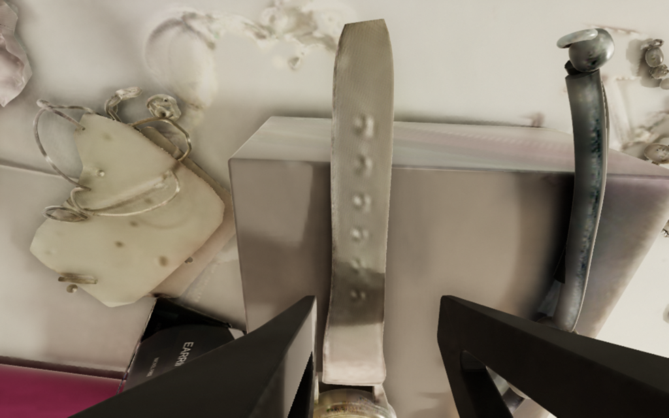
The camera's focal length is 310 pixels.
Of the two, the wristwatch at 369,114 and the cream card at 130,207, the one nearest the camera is the wristwatch.
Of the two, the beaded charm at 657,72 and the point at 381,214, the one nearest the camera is the point at 381,214.
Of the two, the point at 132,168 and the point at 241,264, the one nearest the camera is the point at 241,264.
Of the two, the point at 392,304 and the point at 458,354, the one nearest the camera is the point at 458,354.
